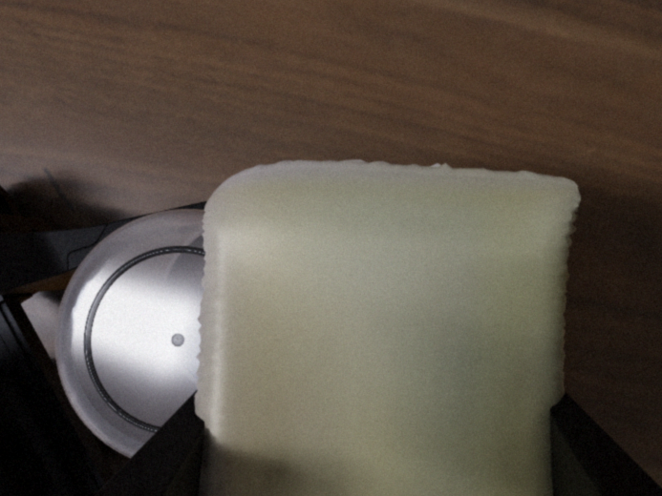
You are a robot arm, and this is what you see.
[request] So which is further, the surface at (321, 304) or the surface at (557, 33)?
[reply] The surface at (557, 33)
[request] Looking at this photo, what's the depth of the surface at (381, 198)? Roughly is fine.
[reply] 12cm
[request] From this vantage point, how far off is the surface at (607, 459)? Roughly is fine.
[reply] 11cm
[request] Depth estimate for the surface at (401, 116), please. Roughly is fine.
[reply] 26cm
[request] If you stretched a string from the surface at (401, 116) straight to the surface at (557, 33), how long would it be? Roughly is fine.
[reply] 7cm
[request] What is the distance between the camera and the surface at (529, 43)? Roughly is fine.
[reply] 25cm
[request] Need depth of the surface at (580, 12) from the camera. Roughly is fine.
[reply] 25cm
